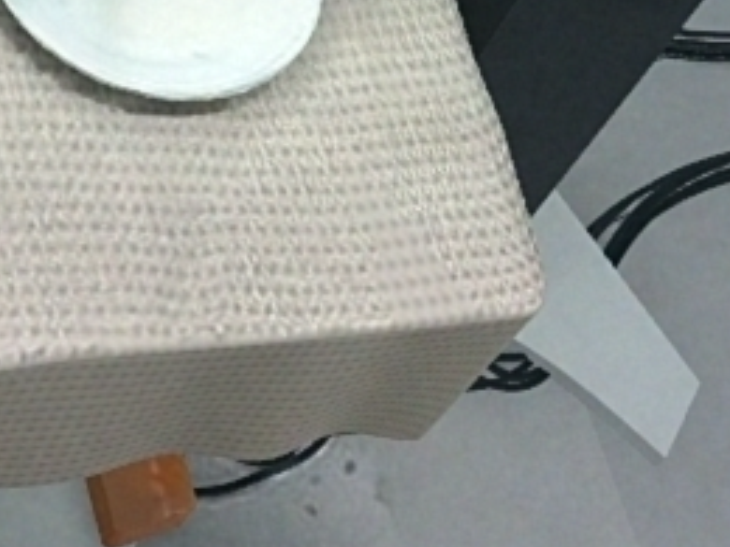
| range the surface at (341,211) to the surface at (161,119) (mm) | 101 |
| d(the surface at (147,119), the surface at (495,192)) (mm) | 187 |
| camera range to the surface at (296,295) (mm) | 981 |
